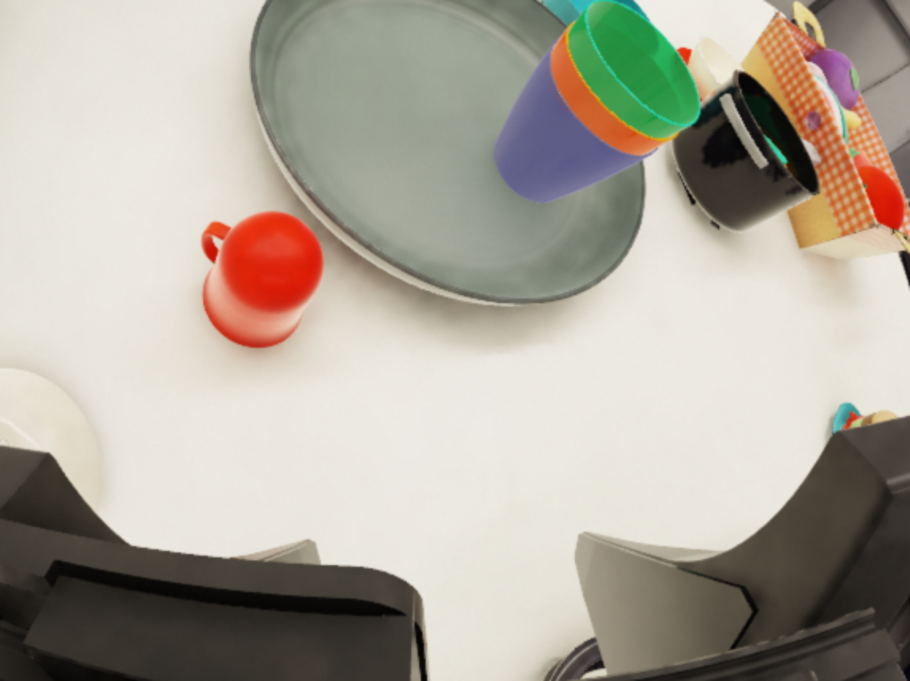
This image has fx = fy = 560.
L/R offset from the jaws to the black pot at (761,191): 23.4 cm right
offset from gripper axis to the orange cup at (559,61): 5.6 cm right, 12.6 cm up
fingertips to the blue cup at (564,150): 19.6 cm
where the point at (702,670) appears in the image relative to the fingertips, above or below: Below
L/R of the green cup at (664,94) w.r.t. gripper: Right
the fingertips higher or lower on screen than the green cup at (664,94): Lower
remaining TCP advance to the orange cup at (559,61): 16.4 cm
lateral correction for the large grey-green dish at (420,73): Left
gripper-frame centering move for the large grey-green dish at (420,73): 1.2 cm left, 11.6 cm up
